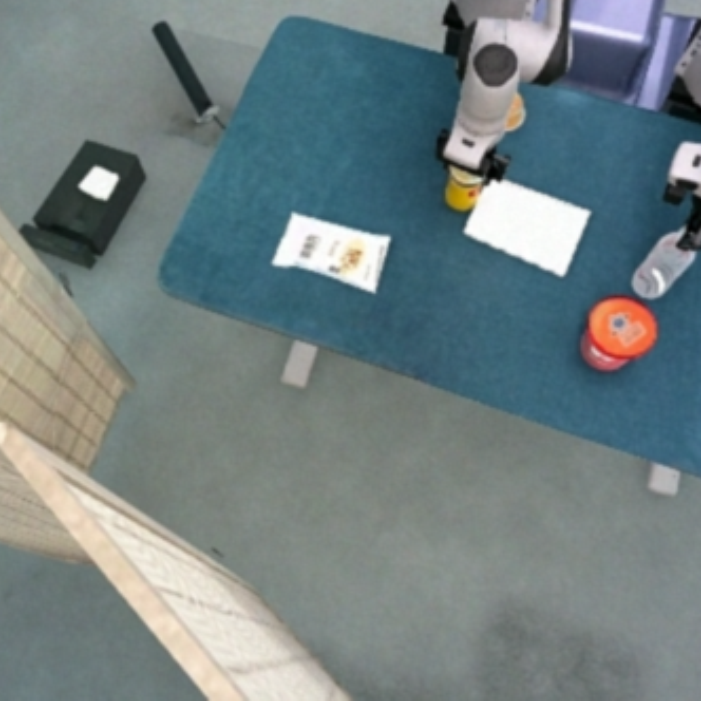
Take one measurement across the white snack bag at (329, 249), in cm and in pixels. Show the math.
Actual size ≈ 20.4 cm
Edge pixels: (283, 237), (381, 264)
Size in pixels = √((381 - 283)² + (264 - 237)²) = 102 px
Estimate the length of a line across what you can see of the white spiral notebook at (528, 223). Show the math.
Actual size ≈ 20.8 cm
Edge pixels: (477, 201), (576, 244)
Size in pixels = √((576 - 477)² + (244 - 201)²) = 108 px
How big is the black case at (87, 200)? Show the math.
Actual size ≈ 30.2 cm
Edge pixels: (67, 238), (116, 150)
Size in pixels = √((116 - 67)² + (238 - 150)²) = 101 px
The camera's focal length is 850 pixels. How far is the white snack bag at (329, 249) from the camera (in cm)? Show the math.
Distance = focal length × actual size / size in pixels = 850 × 20.4 / 102 = 170.0 cm
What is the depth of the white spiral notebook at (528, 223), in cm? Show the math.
Distance = focal length × actual size / size in pixels = 850 × 20.8 / 108 = 163.7 cm
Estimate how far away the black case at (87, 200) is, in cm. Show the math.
Distance = focal length × actual size / size in pixels = 850 × 30.2 / 101 = 254.2 cm
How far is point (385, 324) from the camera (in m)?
1.627
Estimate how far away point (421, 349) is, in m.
1.605
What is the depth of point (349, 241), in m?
1.678
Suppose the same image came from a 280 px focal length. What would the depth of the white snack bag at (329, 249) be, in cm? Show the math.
Distance = focal length × actual size / size in pixels = 280 × 20.4 / 102 = 56.0 cm
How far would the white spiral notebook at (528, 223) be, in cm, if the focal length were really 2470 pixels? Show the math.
Distance = focal length × actual size / size in pixels = 2470 × 20.8 / 108 = 475.7 cm
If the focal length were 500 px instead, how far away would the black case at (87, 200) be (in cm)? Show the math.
Distance = focal length × actual size / size in pixels = 500 × 30.2 / 101 = 149.5 cm
